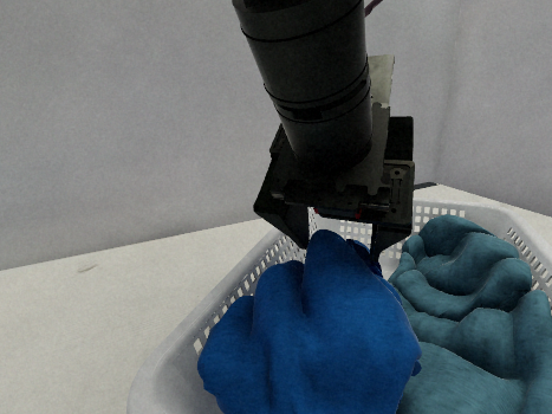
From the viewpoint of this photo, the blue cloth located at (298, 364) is 15.2 cm away.
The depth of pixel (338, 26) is 10.1 cm.
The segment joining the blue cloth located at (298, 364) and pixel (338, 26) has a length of 16.4 cm.
